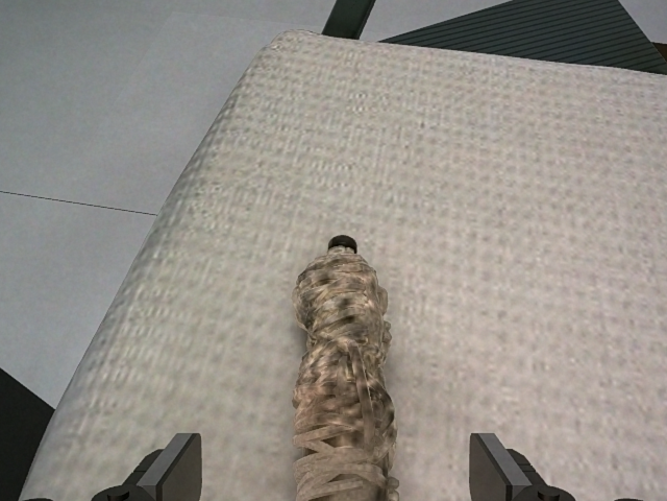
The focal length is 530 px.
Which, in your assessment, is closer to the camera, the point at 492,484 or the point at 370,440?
the point at 492,484

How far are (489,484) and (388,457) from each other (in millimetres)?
57

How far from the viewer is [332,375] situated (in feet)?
0.640

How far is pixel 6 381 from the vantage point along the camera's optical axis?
1.098ft

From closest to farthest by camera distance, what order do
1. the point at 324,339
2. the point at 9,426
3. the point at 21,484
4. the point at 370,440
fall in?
the point at 370,440, the point at 324,339, the point at 9,426, the point at 21,484

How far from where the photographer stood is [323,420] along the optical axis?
18.6 centimetres

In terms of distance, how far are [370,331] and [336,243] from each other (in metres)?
0.052

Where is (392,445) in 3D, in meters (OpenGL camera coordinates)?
(0.021, -0.069, -0.188)

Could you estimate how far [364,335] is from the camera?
8.29 inches

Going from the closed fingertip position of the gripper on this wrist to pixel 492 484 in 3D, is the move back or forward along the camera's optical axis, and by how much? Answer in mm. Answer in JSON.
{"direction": "back", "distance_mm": 32}

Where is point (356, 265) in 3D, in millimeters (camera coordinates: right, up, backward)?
(10, -7, -231)

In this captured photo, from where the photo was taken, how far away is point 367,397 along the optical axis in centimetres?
17.9

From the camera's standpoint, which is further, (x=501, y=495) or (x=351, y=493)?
(x=351, y=493)

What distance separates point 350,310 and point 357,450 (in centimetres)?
5.4

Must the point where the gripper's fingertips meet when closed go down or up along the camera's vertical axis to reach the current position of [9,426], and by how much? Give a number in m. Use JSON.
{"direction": "down", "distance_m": 0.045}

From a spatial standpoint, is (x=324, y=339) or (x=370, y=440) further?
(x=324, y=339)

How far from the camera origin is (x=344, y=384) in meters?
0.188

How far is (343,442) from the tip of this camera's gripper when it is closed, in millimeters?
10

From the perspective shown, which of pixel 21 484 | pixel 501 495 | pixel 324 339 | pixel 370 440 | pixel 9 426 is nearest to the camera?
pixel 501 495

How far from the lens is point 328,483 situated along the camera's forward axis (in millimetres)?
184

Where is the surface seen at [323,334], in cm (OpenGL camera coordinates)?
(-0.4, -3.4, -21.5)

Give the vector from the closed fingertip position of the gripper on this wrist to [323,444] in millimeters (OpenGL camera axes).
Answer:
(-4, 0, -10)

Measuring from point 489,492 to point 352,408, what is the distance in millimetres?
55

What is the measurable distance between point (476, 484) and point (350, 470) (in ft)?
0.139

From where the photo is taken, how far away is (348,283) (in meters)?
0.223

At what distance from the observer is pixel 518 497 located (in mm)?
124
